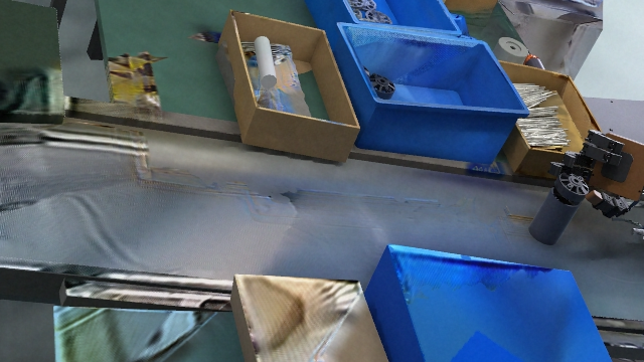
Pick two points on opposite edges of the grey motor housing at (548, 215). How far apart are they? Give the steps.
Real span ~ 7.1 cm
Edges: (539, 209), (566, 226)
Span in pixels = sqrt((566 - 539)**2 + (226 - 209)**2) = 32 px
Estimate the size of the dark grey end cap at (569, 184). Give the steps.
Real span ~ 7.2 cm
Edges: (557, 177), (586, 195)
Span in pixels = sqrt((586 - 557)**2 + (195 - 177)**2) = 34 px
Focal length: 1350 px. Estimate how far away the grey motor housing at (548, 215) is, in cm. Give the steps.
Depth = focal length * real span / span in pixels = 1350 * 7.1 / 32 = 299.5 cm
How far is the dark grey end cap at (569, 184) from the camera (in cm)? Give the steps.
Depth = focal length * real span / span in pixels = 1350 * 7.2 / 34 = 285.9 cm
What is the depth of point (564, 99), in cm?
345.9
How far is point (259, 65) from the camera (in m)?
3.022
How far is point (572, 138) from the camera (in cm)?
330.2
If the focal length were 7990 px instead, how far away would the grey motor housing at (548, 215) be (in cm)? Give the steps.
Depth = focal length * real span / span in pixels = 7990 * 7.1 / 32 = 1772.8 cm
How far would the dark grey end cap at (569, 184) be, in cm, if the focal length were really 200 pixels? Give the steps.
Depth = focal length * real span / span in pixels = 200 * 7.2 / 34 = 42.4 cm
